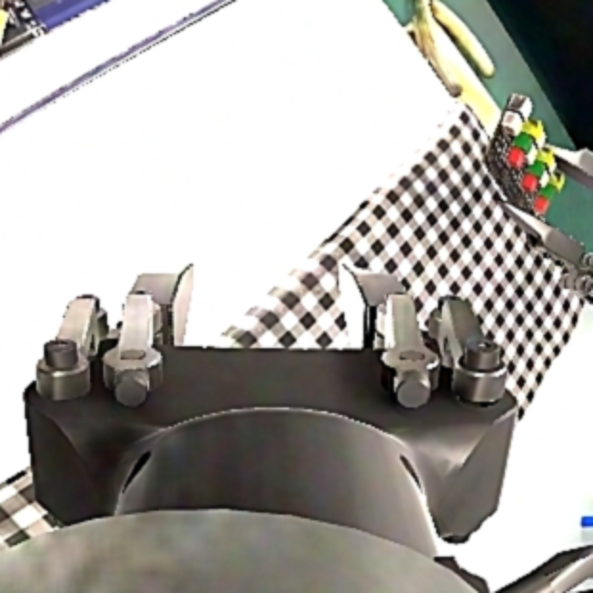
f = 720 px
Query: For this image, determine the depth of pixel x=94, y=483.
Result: 0.115 m from the camera.
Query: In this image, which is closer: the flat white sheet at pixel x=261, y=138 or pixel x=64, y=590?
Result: Pixel x=64, y=590, I think.
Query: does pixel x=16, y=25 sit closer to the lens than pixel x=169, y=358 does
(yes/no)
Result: no
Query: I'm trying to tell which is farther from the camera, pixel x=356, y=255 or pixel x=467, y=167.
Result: The farther one is pixel x=467, y=167.
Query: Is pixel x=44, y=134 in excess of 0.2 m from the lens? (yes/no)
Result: yes
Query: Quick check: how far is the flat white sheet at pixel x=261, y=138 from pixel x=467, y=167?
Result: Roughly 0.184 m in a straight line.
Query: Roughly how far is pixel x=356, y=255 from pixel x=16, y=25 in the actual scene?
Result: It comes to 0.241 m.
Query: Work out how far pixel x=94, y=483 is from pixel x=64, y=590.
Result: Somewhere around 0.070 m.
